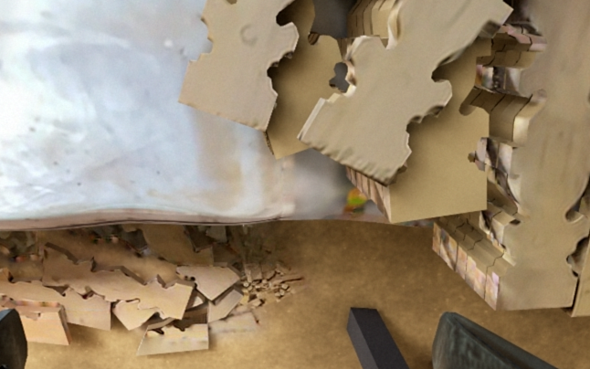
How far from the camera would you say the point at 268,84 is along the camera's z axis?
0.274m

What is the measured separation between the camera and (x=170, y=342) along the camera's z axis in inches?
25.27

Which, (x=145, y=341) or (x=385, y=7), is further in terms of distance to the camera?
(x=145, y=341)

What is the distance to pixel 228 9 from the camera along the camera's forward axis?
252 mm

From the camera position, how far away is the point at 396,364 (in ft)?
1.862

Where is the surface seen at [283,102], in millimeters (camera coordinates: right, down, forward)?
(-12, -59, 292)

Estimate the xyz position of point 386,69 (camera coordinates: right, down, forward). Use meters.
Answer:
(0.049, -0.067, 0.249)

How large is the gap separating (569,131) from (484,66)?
0.067 m

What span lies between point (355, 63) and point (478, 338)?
18.6 centimetres

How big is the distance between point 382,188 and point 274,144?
3.25 inches

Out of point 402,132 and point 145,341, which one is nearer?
point 402,132

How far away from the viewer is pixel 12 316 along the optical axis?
3.23 inches

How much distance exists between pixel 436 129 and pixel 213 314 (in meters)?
0.480

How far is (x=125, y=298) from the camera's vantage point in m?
0.578

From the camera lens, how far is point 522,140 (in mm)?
299

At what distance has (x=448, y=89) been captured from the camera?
0.851ft
